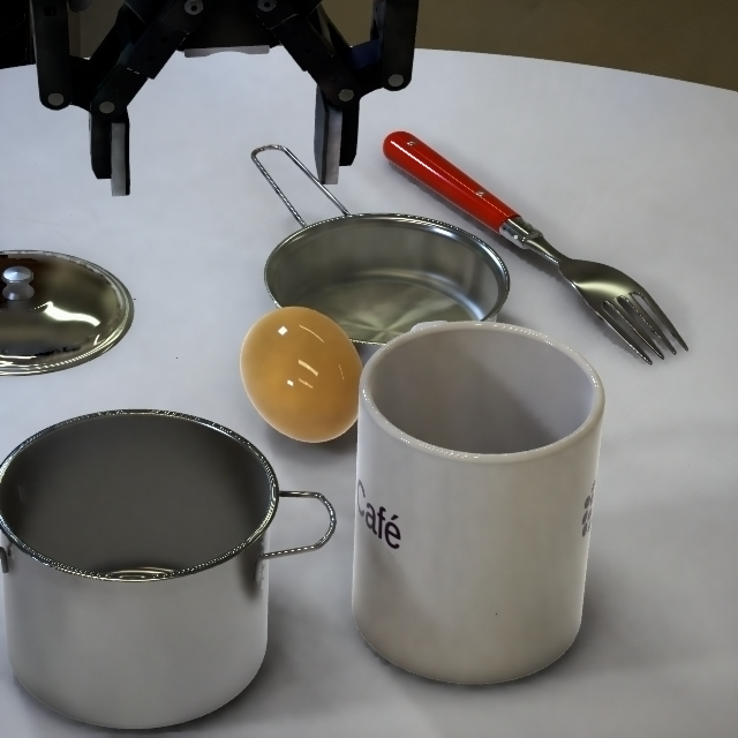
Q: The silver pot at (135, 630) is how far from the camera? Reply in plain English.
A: From the viewpoint of this photo, the silver pot at (135, 630) is 916 millimetres away.
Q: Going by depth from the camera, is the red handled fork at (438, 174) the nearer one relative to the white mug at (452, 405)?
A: no
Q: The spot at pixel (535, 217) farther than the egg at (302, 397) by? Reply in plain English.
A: Taking the egg at (302, 397) as the reference, the spot at pixel (535, 217) is farther away by 175 millimetres.
